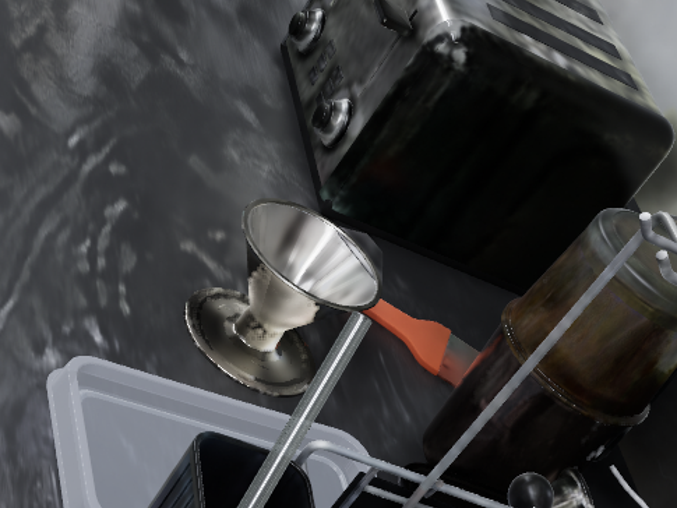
Input: How far into the scene is the metal funnel at (242, 338), counting from the camera?
[A] 0.663m
[B] 1.105m
Output: B
Input: How far into the scene is the toaster at (519, 91), counting from the camera?
[A] 2.172m
[B] 0.436m
[C] 0.745m
[D] 1.272m
Output: D
Input: How far into the scene is the spot at (327, 229), counting from the camera?
[A] 0.772m
[B] 1.127m
[C] 1.645m
[D] 2.401m
Output: B
Input: How far into the scene is the spot at (197, 265), counting from the camera?
[A] 1.160m
[B] 0.301m
[C] 0.591m
[D] 2.278m
Output: A
Input: How far into the scene is the spot at (480, 116), counting from the camera?
[A] 0.344m
[B] 1.280m
[C] 2.470m
[D] 0.663m
Output: B
